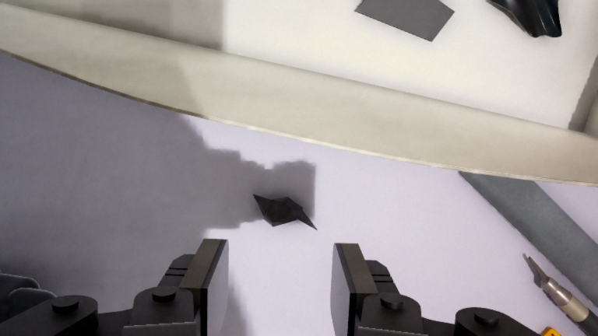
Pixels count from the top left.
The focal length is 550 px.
Estimate the distance that separates the hobby knife located at column 557, row 295 and point column 135, row 164. Use centimeters. Digits only. 19.8
Point column 178, row 82 or point column 115, row 267, which one's closer? point column 178, row 82
Which has the lower depth value, point column 491, row 124 or the hobby knife located at column 557, row 295? point column 491, row 124
Taking depth into account, what's the distance between point column 115, row 267 and point column 491, row 124 in centimeters? Digits only. 17.4
Using depth, how far is point column 346, row 224 from point column 288, row 330 in centimeters? Digits only. 5.8
Depth-wise, which is further back, point column 288, row 330 or point column 575, row 169? point column 288, row 330
